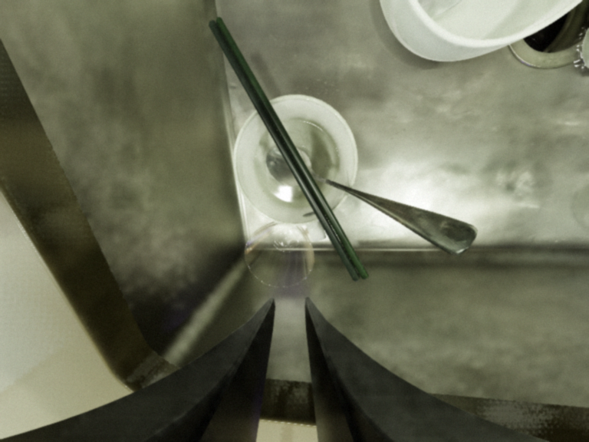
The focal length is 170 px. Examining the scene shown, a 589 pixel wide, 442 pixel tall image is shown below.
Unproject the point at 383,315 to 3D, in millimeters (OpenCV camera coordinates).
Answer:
(86, 91, 166)

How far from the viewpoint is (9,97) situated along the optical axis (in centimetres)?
6.5

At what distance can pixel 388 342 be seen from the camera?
0.467ft

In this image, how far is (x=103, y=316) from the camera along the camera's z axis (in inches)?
3.64

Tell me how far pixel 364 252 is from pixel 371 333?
0.119m

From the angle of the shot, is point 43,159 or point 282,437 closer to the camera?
point 43,159

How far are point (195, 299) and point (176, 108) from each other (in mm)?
175

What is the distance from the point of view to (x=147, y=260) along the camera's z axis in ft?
0.403

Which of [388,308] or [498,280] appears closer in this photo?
[388,308]

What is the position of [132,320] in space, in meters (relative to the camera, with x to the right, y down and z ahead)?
(-0.101, 0.062, 0.107)

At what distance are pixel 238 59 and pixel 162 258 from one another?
0.159 meters

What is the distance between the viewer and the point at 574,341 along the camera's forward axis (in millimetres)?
135

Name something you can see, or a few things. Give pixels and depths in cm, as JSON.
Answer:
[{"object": "chopstick", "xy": [215, 29], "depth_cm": 11.8}, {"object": "small glass", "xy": [264, 251], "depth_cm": 22.5}, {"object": "metal utensil", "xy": [451, 239], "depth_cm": 10.8}]

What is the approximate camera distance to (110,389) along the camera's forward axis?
0.103 m

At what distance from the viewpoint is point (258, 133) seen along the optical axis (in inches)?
6.84

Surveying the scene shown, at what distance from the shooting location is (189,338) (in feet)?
0.501

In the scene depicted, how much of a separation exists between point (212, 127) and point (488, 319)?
334 millimetres

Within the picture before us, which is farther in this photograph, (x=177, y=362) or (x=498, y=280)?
(x=498, y=280)
